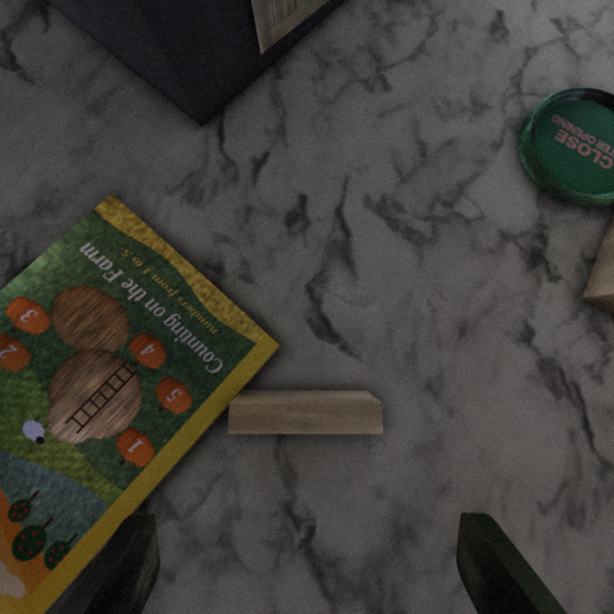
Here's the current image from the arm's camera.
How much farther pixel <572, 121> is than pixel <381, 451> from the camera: 2.5 cm.
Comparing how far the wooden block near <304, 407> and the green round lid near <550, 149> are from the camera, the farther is the green round lid.
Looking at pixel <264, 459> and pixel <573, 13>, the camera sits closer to pixel <264, 459>.
